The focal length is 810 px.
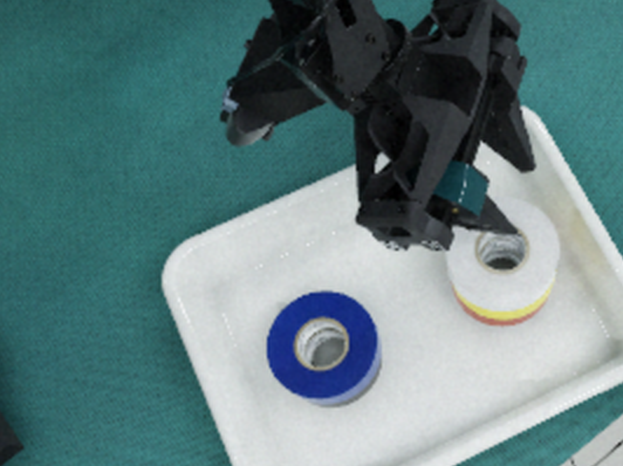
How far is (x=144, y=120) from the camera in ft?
2.296

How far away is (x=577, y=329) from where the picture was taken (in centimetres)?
55.4

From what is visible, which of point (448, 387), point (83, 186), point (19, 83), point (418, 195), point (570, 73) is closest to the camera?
point (418, 195)

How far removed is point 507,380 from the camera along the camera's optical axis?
551 mm

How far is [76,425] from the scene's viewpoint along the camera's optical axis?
2.002 ft

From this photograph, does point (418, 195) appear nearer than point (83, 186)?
Yes

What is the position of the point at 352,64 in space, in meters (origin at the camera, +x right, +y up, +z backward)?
(0.021, 0.078, -0.393)

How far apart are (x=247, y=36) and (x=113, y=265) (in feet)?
0.714

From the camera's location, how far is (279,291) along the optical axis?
2.016 feet

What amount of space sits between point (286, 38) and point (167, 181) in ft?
0.916

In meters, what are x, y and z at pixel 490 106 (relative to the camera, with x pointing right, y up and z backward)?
(0.102, 0.072, -0.463)

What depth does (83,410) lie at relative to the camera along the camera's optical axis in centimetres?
61.3

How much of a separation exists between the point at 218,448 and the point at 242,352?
70mm

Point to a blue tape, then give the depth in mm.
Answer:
[322, 305], 561 mm

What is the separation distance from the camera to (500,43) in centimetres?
46.0

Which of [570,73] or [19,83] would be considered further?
[19,83]

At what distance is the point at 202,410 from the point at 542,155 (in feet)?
0.997

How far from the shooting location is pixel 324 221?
61.5 centimetres
